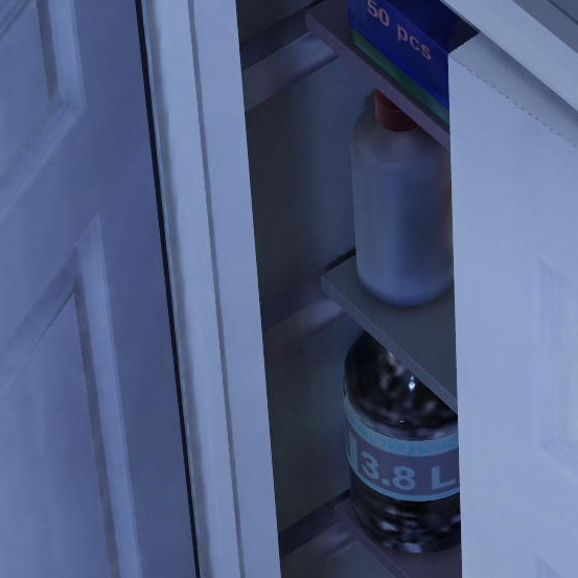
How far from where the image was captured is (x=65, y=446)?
9.792 feet

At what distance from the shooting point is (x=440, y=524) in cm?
367.6

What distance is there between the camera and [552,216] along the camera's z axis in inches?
94.81

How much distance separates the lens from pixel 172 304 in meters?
3.163

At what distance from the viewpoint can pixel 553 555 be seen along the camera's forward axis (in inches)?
104.33

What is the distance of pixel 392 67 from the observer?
3.201 m

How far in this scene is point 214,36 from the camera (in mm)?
2994

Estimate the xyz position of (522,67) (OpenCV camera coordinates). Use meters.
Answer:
(0.140, -0.133, 2.390)

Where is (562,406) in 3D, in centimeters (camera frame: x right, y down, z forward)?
(17.6, 7.5, 254.8)

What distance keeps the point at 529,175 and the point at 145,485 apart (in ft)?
2.741

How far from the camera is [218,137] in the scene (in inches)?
120.93

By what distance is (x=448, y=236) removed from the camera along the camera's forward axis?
3.441 m

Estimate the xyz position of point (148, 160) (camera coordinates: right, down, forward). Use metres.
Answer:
(-0.104, -0.096, 2.960)

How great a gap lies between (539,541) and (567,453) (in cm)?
10.4
